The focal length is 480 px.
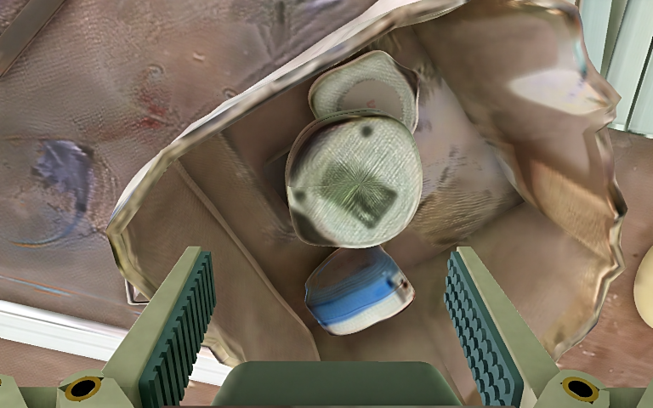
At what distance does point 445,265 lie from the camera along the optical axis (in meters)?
0.303

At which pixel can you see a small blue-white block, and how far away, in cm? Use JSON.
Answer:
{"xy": [344, 306], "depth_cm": 25.7}

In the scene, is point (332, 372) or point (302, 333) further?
point (302, 333)

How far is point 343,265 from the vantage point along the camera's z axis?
27.5 centimetres

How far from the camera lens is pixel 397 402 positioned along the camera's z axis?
1.63 inches

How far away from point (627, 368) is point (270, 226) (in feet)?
0.932

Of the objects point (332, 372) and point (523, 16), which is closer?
point (332, 372)

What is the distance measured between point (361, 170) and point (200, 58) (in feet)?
0.383

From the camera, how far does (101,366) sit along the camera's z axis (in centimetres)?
32.2

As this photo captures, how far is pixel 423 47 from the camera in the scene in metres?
0.272

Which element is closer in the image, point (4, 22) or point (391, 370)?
point (391, 370)

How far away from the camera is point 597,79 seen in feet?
0.611

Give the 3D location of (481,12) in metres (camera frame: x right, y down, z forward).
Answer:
(0.063, -0.078, 0.196)

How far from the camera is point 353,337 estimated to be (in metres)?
0.300

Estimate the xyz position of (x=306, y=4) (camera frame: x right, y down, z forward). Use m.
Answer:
(-0.011, -0.110, 0.266)

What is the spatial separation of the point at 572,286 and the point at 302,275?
0.155 metres

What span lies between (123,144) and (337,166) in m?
0.135

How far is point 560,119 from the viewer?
0.711 ft
